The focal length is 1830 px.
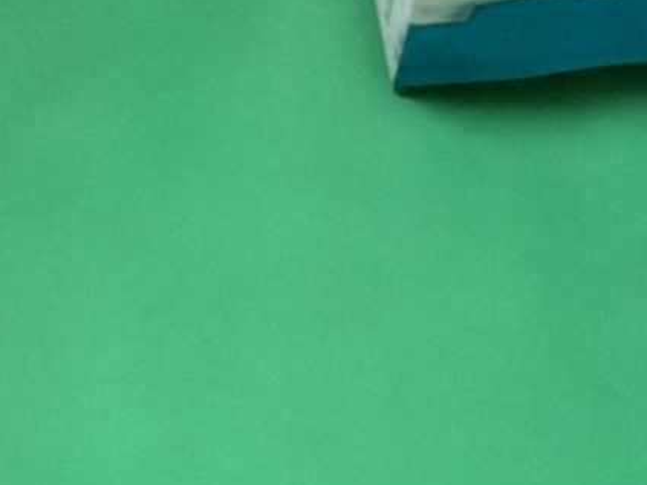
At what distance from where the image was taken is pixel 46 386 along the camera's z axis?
0.233 metres

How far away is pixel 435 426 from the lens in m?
0.241

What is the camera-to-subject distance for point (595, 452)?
0.244 metres

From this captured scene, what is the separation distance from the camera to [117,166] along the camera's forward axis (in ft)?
0.812

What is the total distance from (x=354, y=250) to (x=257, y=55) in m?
0.032

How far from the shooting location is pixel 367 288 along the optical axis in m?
0.247

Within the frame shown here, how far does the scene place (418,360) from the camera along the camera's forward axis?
0.244 meters

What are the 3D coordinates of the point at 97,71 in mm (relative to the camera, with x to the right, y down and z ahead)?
(-30, -23, 253)

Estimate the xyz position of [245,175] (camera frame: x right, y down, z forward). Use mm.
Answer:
(-10, -9, 251)

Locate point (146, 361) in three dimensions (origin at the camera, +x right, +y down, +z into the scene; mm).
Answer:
(-23, 15, 237)

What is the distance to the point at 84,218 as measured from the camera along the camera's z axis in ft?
0.799

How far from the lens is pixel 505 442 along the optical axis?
0.242 m

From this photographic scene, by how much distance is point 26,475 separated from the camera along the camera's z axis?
0.228 metres
